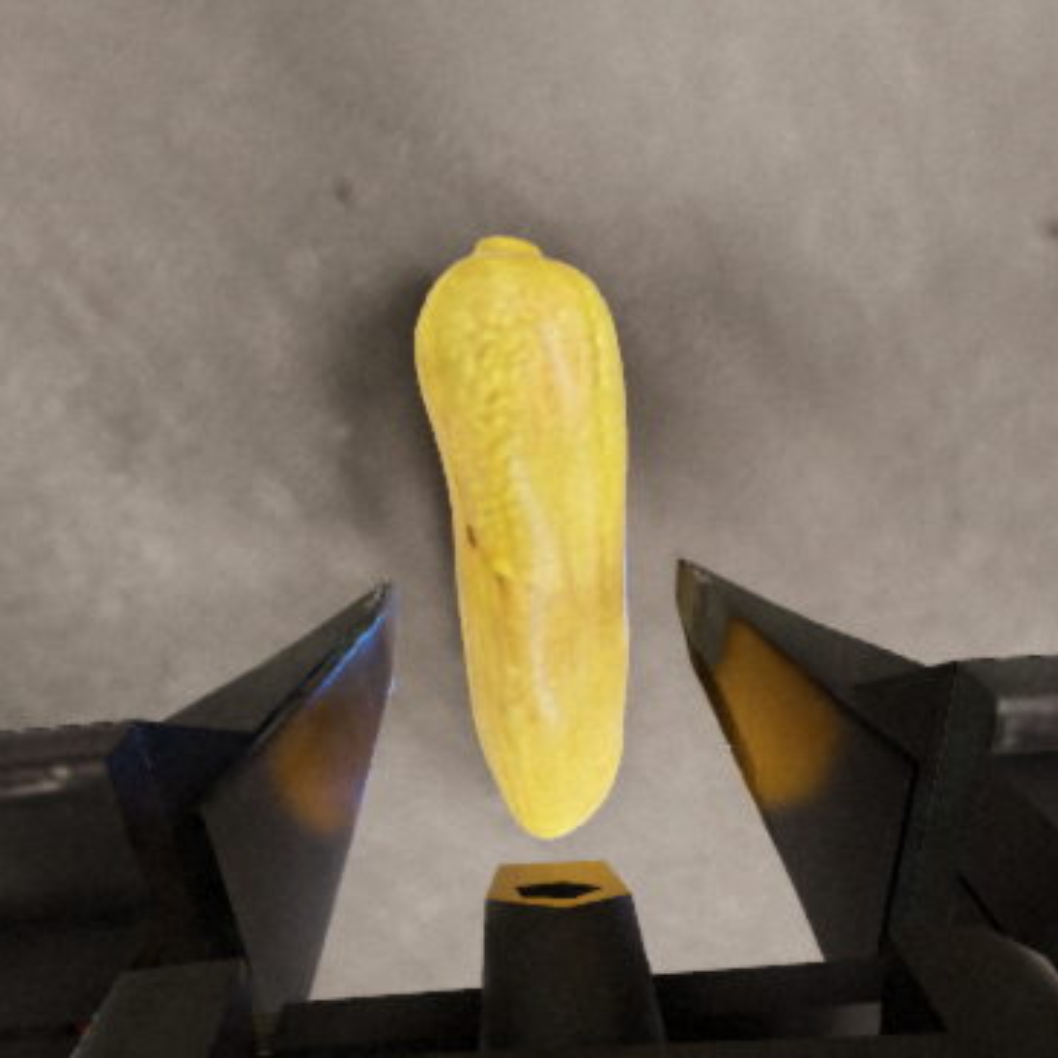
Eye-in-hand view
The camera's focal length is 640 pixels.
the yellow corn aperture needed = 3.4 centimeters
the yellow corn maximum length = 12.3 centimeters
sensor-to-yellow corn distance = 10.9 centimeters
